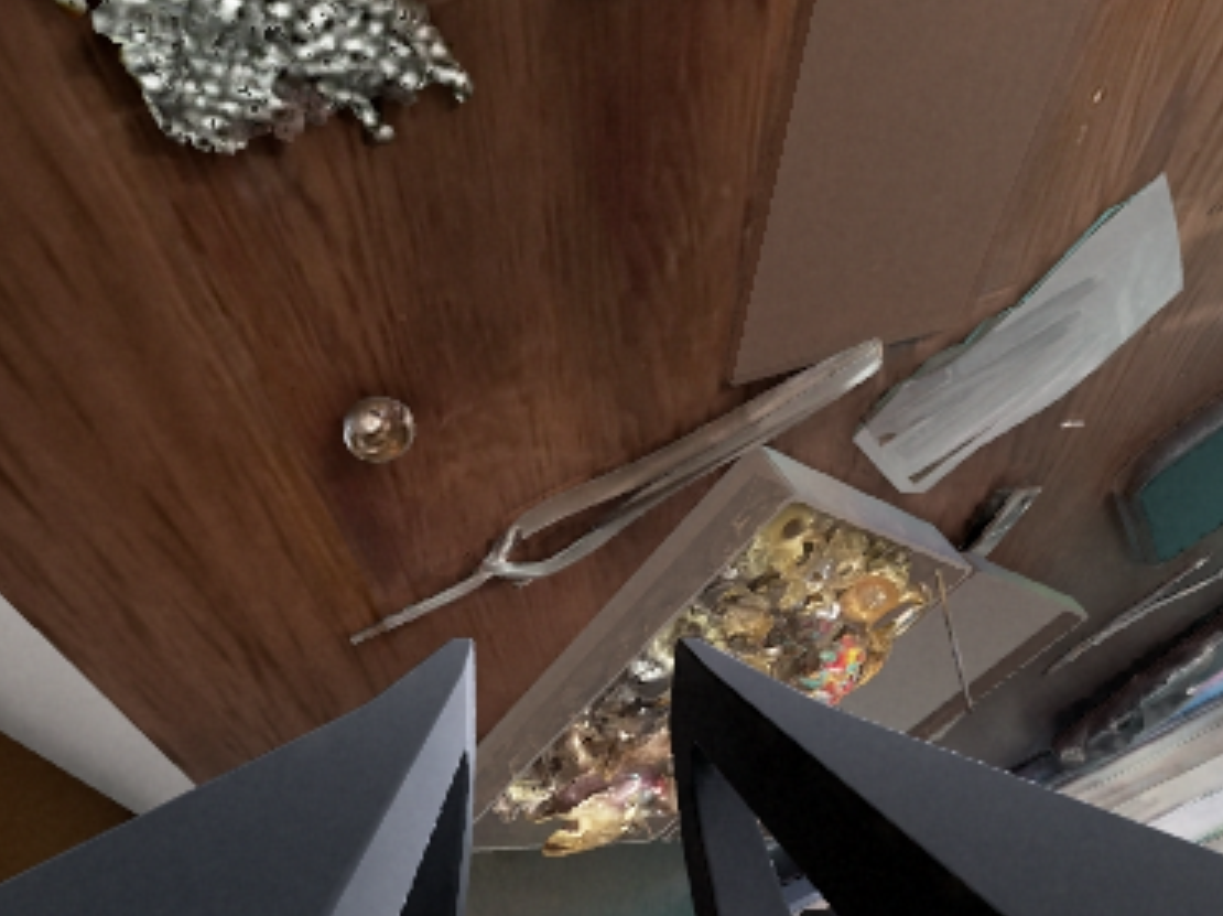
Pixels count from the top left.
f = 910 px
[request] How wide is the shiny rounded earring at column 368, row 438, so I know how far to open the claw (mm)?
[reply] 11 millimeters
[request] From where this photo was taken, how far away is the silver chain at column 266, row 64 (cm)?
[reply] 10 centimeters
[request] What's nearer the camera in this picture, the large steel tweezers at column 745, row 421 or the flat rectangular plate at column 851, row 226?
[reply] the flat rectangular plate
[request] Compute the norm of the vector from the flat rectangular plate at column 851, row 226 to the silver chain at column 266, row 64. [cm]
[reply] 10 centimeters
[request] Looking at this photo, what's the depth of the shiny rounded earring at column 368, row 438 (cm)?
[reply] 15 centimeters
